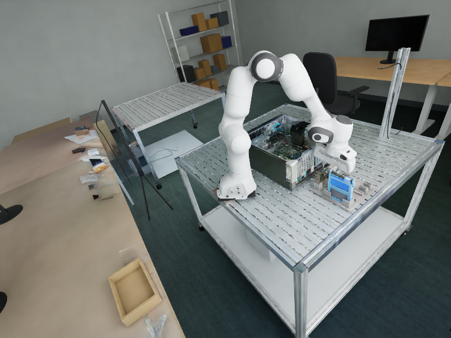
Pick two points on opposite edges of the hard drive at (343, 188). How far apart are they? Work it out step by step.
Physical size ≈ 11.1 cm
Opposite edges: (328, 182), (352, 192)
Apparent size = √((352 − 328)² + (192 − 182)²) = 26 px
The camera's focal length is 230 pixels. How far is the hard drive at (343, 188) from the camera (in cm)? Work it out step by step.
Distance = focal length × physical size ÷ apparent size = 230 × 11.1 ÷ 26 = 98.2 cm
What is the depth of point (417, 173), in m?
2.24
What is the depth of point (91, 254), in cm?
121.7
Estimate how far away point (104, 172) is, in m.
1.91
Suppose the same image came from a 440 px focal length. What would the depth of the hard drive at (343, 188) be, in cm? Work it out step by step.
Distance = focal length × physical size ÷ apparent size = 440 × 11.1 ÷ 26 = 187.8 cm
